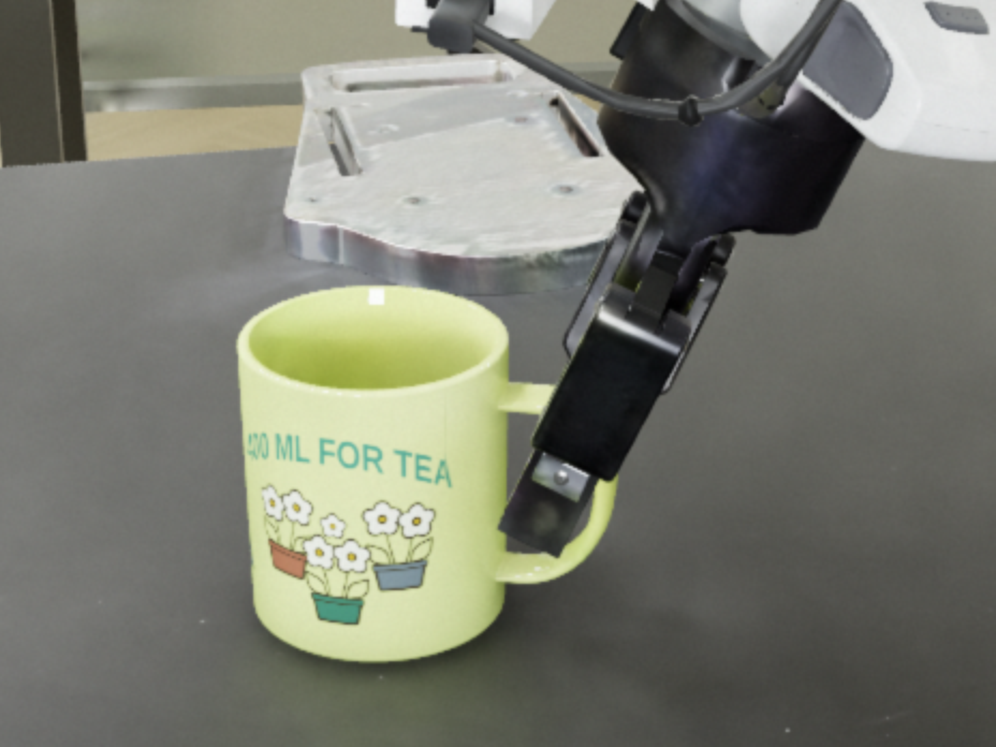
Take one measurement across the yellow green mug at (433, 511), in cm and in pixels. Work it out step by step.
Physical span ≈ 12.0 cm
Opposite edges: (418, 287), (443, 650)
Span in the image = √((443 − 418)² + (650 − 287)²) = 364 px
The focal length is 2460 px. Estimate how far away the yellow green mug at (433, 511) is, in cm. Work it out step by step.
Distance from the camera = focal length × physical span ÷ span in the image = 2460 × 12.0 ÷ 364 = 81.1 cm
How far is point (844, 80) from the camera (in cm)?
64.5
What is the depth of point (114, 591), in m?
0.826
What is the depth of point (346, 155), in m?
1.194
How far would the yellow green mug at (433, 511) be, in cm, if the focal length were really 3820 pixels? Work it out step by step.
Distance from the camera = focal length × physical span ÷ span in the image = 3820 × 12.0 ÷ 364 = 125.9 cm
